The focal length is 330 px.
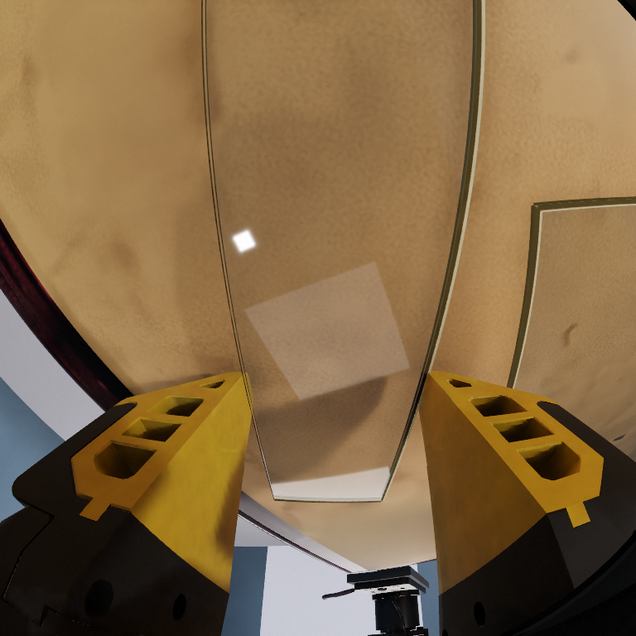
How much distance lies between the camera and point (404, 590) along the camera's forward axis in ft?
1.08

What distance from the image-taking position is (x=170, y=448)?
5.2 cm

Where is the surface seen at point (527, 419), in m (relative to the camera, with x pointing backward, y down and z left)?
(-0.057, 0.021, -0.044)

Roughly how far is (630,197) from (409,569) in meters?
0.41

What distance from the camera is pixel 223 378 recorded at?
0.284 feet

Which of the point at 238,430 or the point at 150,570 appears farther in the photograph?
the point at 238,430

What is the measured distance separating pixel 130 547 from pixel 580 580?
5.9 cm

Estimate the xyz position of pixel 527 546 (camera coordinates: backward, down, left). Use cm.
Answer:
(-3.3, 3.4, -3.1)

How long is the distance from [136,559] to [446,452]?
0.07 m

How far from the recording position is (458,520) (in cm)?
6.0

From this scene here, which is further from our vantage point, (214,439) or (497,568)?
(214,439)

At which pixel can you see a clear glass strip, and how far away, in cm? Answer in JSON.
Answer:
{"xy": [342, 320], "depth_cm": 7.9}

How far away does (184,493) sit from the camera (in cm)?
5.1

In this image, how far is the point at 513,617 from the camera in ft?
0.10

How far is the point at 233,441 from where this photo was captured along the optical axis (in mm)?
81

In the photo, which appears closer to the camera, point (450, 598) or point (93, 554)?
point (93, 554)

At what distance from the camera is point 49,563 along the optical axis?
0.02m

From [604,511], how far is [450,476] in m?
0.04
